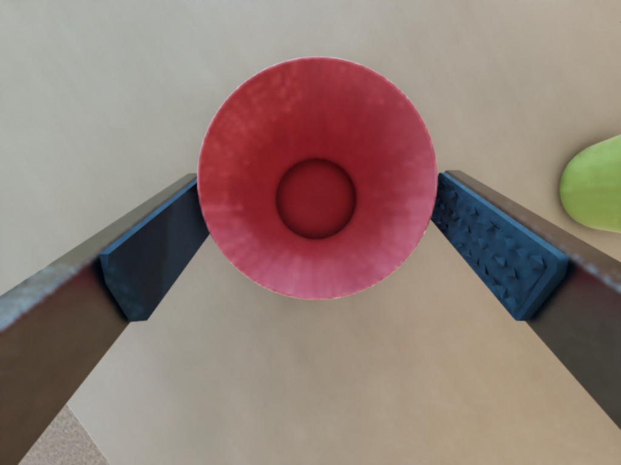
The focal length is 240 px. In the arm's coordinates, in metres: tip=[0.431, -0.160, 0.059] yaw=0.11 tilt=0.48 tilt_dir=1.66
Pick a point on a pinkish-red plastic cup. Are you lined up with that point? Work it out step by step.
Pinkish-red plastic cup: at (304, 146)
Where the gripper would land: (319, 203)
Error right in the picture ≈ -0.009 m
Error up in the picture ≈ 0.030 m
Picture right, in the arm's axes = (cos(yaw), sin(yaw)) = (cos(0.11), sin(0.11)) = (0.994, 0.110)
Picture up, in the arm's axes = (-sin(yaw), cos(yaw)) = (-0.110, 0.994)
Move = error right × picture right + error up × picture up = -0.009 × (0.994, 0.110) + 0.030 × (-0.110, 0.994) = (-0.012, 0.029) m
New position = tip + move = (0.431, -0.160) + (-0.012, 0.029) = (0.419, -0.131) m
Distance to move = √((-0.012)² + 0.029²) = 0.031 m
Lined up (within 0.02 m)? 0.031 ≥ 0.02, so no
